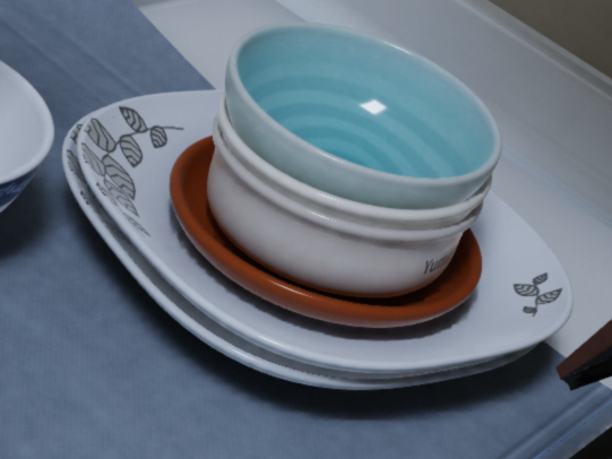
[request] Tell which is farther away: the point at column 209, row 419 or the point at column 161, row 136.
[reply] The point at column 161, row 136
[request] How much distance separates the camera from the teal swirl bowl @ column 399, row 149?
[reply] 72.6 centimetres
[request] Along the viewing direction, how far away is the cream bowl @ column 335, row 208?
[reply] 64.3 centimetres
[request] What's the depth of the point at column 83, row 382 in this frame?
[reply] 62.6 centimetres
[request] Estimate how far the cream bowl @ column 335, row 208 lies from the teal swirl bowl @ column 399, row 149 in the physical scene.
[reply] 9.2 centimetres
